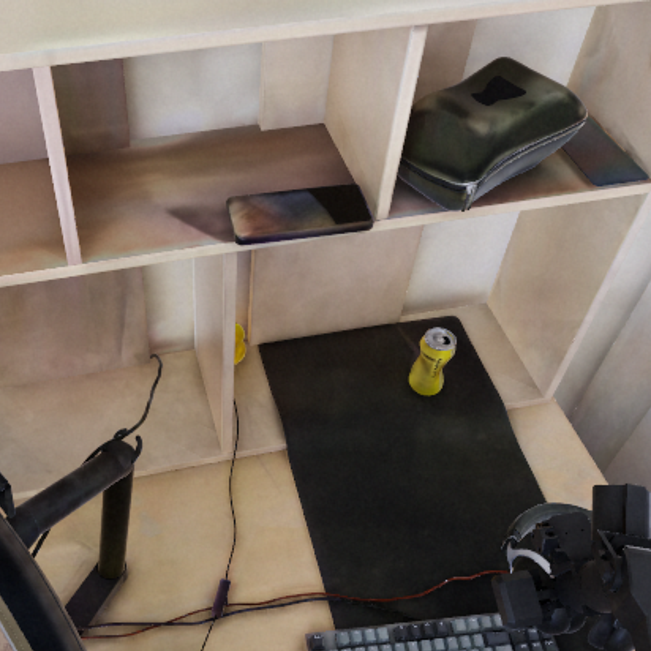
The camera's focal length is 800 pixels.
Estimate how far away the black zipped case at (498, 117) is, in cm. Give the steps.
Actual span: about 22.1 cm
Endpoints: (404, 179), (555, 81)
Span in pixels = sqrt((555 - 404)^2 + (179 - 81)^2) = 180 px
Distance from the camera = focal length * actual span / span in pixels = 800 * 22.1 / 180 = 98.2 cm
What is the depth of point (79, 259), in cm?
97.4
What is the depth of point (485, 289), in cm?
163.4
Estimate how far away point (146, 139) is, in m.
1.148
